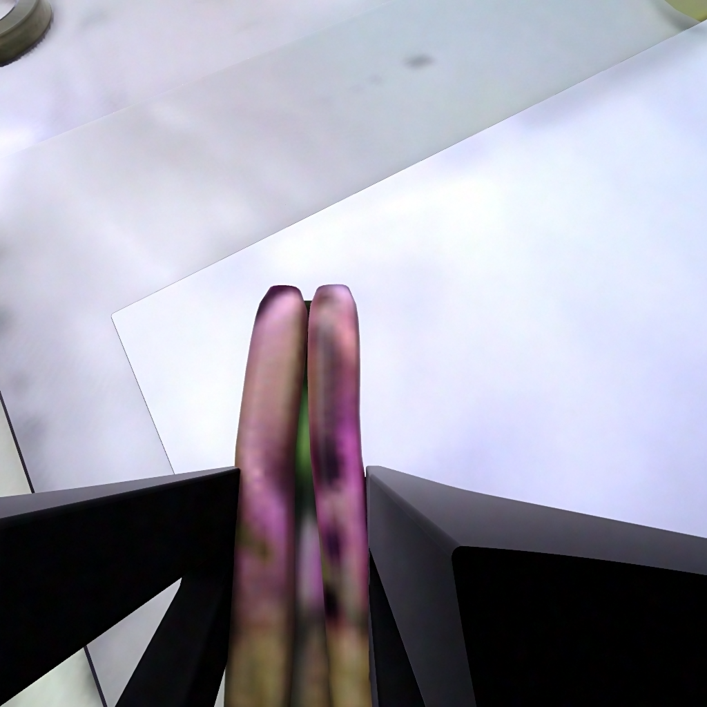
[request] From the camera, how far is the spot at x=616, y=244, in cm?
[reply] Close to 15.0 cm.
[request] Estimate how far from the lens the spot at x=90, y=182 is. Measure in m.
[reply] Somewhere near 0.164 m.
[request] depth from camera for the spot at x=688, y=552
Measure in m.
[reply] It's 0.015 m away.
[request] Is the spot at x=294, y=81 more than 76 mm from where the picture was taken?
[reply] yes
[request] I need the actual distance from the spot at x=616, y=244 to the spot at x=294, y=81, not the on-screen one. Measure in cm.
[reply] My estimate is 16.1 cm.
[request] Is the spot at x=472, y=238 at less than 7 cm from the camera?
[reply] no
